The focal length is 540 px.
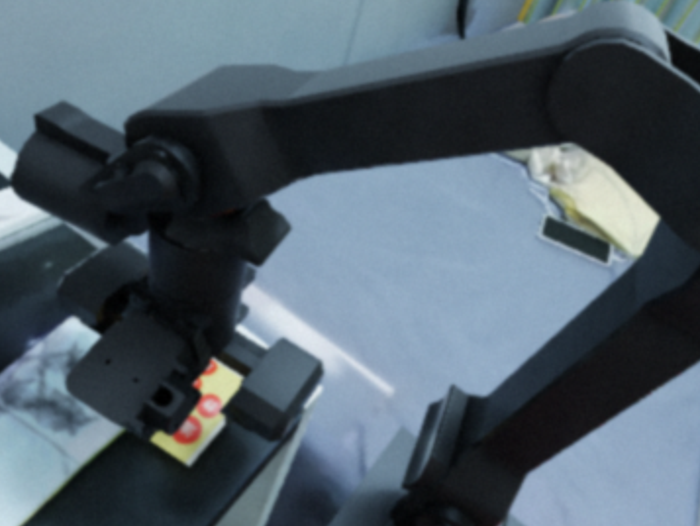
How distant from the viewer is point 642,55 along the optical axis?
151 millimetres

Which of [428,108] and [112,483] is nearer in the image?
[428,108]

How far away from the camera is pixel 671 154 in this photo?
0.523 feet

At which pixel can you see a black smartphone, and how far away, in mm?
[579,238], 1178 mm

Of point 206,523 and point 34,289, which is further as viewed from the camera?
point 34,289

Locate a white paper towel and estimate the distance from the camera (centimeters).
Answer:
[10,438], 42.8 centimeters

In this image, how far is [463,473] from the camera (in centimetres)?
31.9

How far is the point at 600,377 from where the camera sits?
0.794ft

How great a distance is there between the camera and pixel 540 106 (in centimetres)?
17.7

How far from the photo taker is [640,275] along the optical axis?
227mm

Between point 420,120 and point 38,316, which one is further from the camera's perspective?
point 38,316

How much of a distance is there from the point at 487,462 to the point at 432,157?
0.643ft

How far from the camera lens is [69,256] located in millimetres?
552

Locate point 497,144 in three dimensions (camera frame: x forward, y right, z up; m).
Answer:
(0.192, 0.055, 0.044)

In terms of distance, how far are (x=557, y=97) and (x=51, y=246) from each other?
0.526 meters

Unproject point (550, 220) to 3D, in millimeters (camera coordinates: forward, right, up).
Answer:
(1195, 463, 99)

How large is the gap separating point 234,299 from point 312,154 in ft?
0.472

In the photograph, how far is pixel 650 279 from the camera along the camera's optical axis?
0.214 m

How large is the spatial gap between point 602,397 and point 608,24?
0.169 metres
